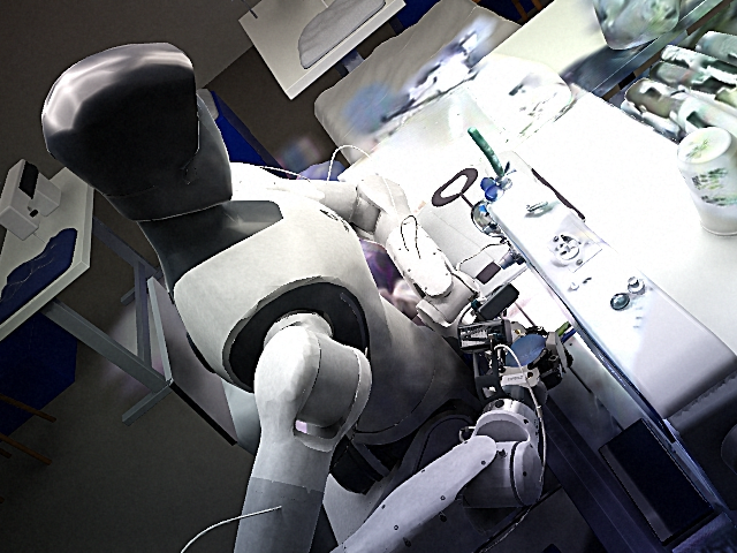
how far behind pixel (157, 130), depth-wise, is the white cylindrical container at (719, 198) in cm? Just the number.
17
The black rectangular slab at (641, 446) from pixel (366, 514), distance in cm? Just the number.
61
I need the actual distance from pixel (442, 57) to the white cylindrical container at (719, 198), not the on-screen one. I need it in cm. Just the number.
112
